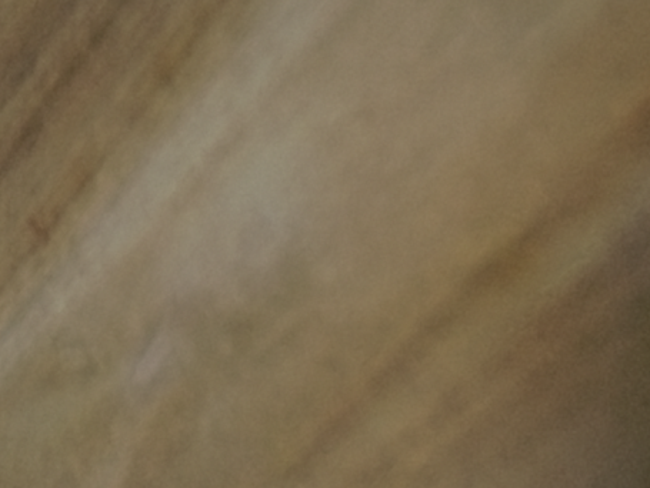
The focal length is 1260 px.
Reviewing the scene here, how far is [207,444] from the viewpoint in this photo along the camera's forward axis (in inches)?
6.95

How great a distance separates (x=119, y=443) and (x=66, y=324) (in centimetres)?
2.0

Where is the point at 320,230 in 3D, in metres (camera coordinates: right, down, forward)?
(-0.001, -0.002, 0.159)

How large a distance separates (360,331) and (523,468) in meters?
0.027

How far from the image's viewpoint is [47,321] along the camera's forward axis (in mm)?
194

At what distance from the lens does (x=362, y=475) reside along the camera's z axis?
0.526 ft

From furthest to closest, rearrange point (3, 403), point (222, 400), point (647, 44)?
point (3, 403), point (222, 400), point (647, 44)

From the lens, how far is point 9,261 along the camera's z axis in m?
0.198

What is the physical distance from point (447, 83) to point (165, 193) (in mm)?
49

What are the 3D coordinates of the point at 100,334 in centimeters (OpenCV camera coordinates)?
(-3.3, 1.3, 18.7)

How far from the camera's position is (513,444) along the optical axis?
14.6cm

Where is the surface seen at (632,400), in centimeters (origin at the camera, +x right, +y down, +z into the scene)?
(3.3, 1.7, 13.6)

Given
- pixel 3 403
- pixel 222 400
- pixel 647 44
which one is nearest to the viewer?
pixel 647 44

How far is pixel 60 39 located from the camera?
7.25 inches

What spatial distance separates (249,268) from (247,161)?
14 mm

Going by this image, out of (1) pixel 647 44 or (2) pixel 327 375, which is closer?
(1) pixel 647 44

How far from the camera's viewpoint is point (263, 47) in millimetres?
161

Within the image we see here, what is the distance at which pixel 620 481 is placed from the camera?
13.8 cm

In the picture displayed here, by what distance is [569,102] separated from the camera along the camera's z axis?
0.136 m

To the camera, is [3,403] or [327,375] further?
[3,403]

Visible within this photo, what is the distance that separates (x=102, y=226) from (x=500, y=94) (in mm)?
69

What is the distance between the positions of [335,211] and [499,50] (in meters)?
0.031

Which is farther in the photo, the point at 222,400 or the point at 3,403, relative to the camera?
the point at 3,403
